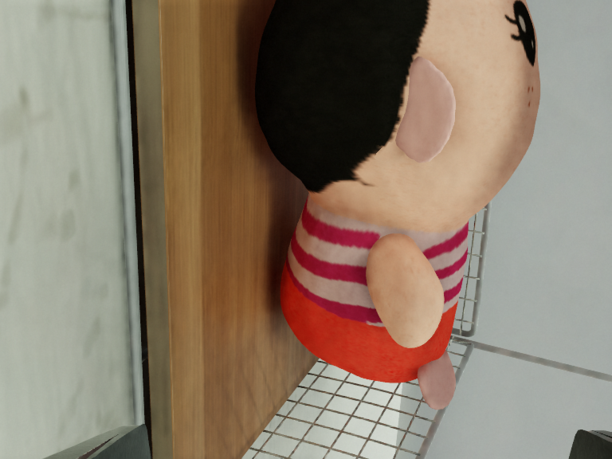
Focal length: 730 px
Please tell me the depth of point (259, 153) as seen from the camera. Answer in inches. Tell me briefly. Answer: 10.4 inches.
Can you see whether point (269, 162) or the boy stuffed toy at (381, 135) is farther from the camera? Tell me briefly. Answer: Point (269, 162) is further.
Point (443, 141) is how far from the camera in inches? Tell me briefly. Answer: It's roughly 8.0 inches from the lens.
